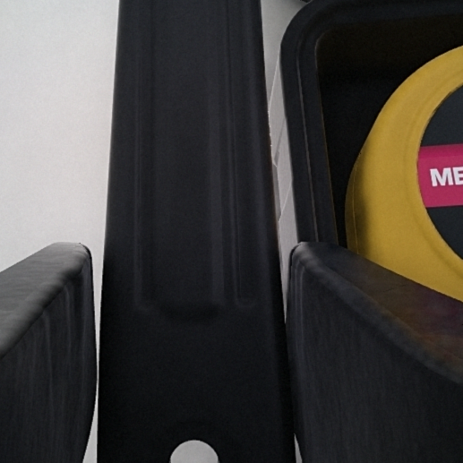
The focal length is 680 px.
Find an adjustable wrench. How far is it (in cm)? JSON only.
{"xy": [161, 380], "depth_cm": 8.5}
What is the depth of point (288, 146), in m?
0.13
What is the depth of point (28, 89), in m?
0.17
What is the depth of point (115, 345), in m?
0.09
